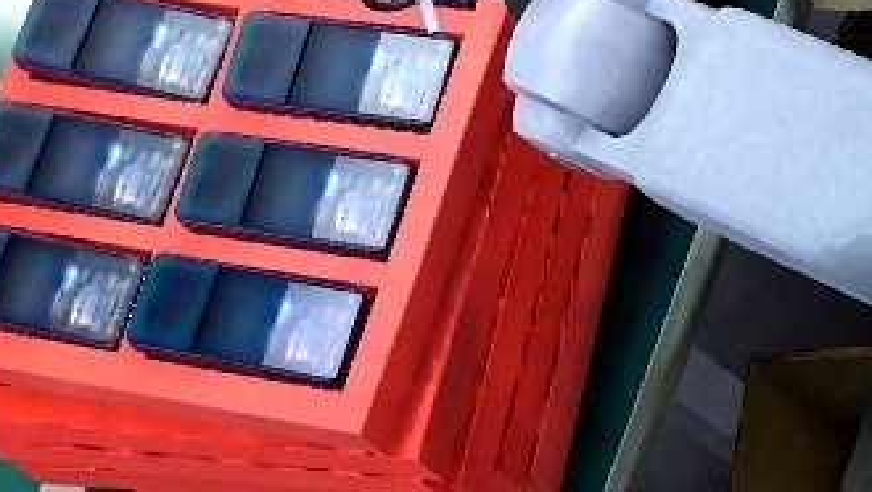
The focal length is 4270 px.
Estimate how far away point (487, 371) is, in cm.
219.7
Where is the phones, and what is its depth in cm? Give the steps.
Position in the image: (247, 308)
Endpoints: (239, 372), (259, 270)
Span in pixels = sqrt((259 - 239)^2 + (372 - 270)^2) = 104 px
True span: about 5.5 cm
Depth = focal length * true span / span in pixels = 4270 * 5.5 / 104 = 225.8 cm
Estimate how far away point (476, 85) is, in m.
2.171
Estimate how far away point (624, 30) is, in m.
1.992
